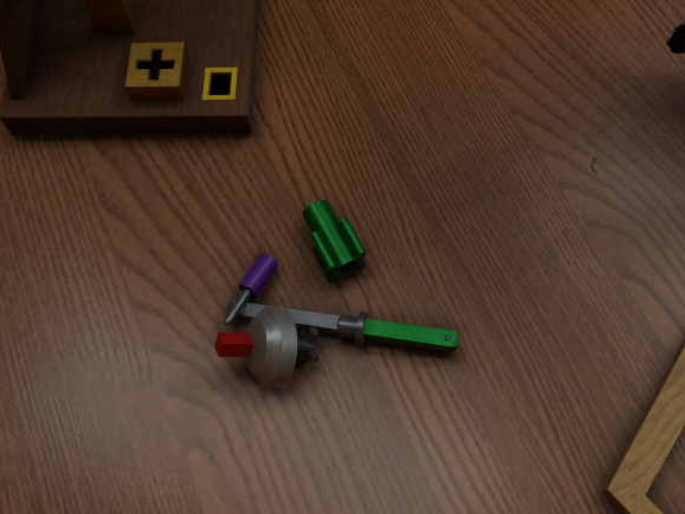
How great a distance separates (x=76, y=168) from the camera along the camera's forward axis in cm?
50.9

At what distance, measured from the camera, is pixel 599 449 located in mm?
431

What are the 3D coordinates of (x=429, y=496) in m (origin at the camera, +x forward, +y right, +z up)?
(0.422, 0.048, -0.133)

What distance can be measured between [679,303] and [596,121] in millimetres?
134

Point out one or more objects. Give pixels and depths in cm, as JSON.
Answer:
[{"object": "green finned cylinder", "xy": [340, 249], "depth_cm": 45.8}, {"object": "silver stepped disc", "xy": [271, 365], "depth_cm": 41.6}]

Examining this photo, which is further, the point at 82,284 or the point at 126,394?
the point at 82,284

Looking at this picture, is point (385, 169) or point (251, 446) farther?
point (385, 169)

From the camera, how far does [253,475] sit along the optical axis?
0.43 m

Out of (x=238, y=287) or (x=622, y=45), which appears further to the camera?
(x=622, y=45)

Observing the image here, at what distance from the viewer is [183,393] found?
446 millimetres

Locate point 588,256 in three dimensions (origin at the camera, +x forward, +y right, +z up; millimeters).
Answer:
(478, 153, 0)

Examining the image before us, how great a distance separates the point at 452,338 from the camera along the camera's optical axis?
1.437 ft

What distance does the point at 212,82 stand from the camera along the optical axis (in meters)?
0.51

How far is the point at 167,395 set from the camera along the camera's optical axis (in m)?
0.45

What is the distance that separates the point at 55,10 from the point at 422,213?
0.30 meters

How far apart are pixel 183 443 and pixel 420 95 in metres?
0.28

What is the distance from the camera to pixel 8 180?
50.7 centimetres

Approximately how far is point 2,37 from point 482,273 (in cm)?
33.3
